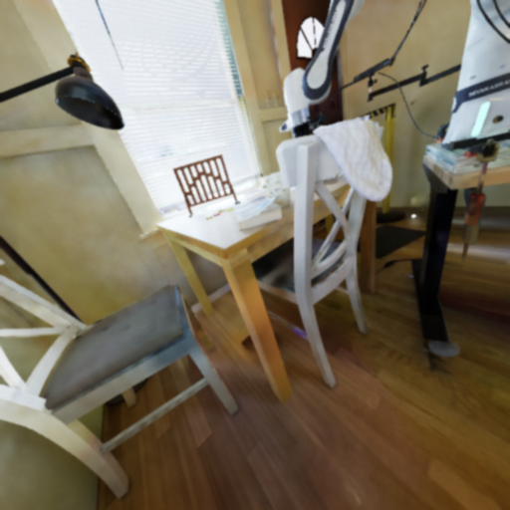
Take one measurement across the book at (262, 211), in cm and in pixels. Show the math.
Real size ~ 12.4 cm
Edge pixels: (237, 219), (279, 206)
Apparent size = sqrt((279 - 237)**2 + (219 - 206)**2) = 44 px
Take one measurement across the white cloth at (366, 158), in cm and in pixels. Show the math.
Real size ~ 19.3 cm
Edge pixels: (341, 121), (389, 190)
Apparent size = sqrt((389 - 341)**2 + (190 - 121)**2) = 84 px
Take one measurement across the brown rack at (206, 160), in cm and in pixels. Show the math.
Real size ~ 26.2 cm
Edge pixels: (182, 192), (228, 177)
Apparent size = sqrt((228 - 182)**2 + (192 - 177)**2) = 48 px
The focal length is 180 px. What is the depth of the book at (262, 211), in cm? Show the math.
Depth = focal length * real size / apparent size = 180 * 12.4 / 44 = 50.7 cm
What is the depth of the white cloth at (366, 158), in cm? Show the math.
Depth = focal length * real size / apparent size = 180 * 19.3 / 84 = 41.4 cm
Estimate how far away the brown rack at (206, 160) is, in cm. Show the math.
Depth = focal length * real size / apparent size = 180 * 26.2 / 48 = 98.2 cm
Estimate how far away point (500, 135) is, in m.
0.505
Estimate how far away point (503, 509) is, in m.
0.435
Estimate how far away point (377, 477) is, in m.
0.523
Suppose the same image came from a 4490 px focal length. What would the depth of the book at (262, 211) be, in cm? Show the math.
Depth = focal length * real size / apparent size = 4490 * 12.4 / 44 = 1265.4 cm
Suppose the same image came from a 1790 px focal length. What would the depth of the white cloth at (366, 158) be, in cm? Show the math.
Depth = focal length * real size / apparent size = 1790 * 19.3 / 84 = 411.3 cm
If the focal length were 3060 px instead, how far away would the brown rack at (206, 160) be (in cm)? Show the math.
Depth = focal length * real size / apparent size = 3060 * 26.2 / 48 = 1670.2 cm
